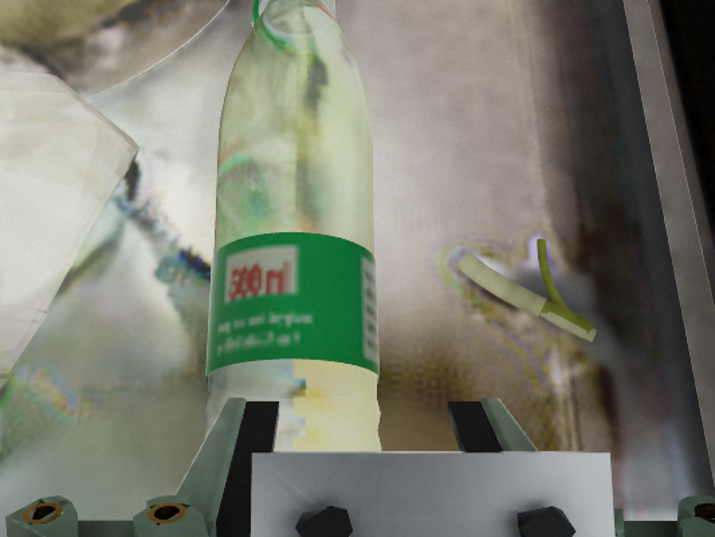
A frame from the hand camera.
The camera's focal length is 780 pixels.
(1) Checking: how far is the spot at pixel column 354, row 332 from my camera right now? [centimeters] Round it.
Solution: 26 cm
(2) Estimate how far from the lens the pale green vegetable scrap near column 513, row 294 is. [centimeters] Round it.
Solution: 32 cm
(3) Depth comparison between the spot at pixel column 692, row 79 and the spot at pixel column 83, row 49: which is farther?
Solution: the spot at pixel column 83, row 49
